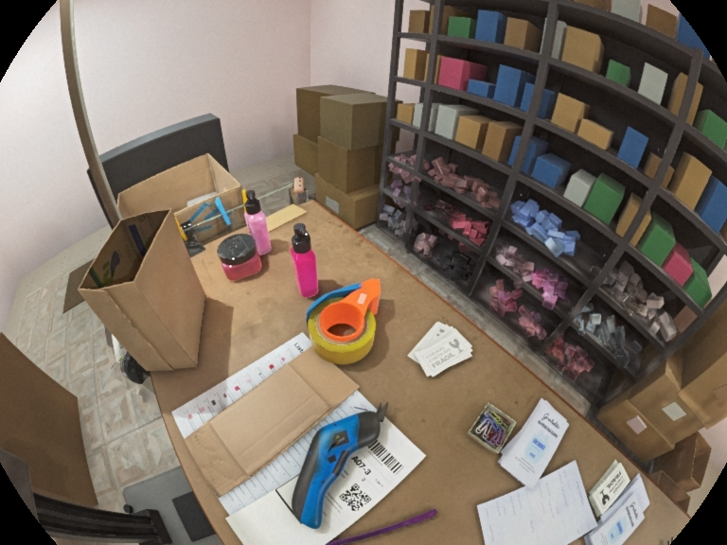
[request] What's the range from the camera to the white printed list sheet at <208, 409>?
[reply] 38.3 centimeters
[request] From where this photo was taken, how far away is the dark pink pump bottle at <310, 272>?
[reply] 52.4 centimeters
[request] Is the camera more than 90 centimeters away from the brown cardboard box at <126, 279>?
[reply] nope
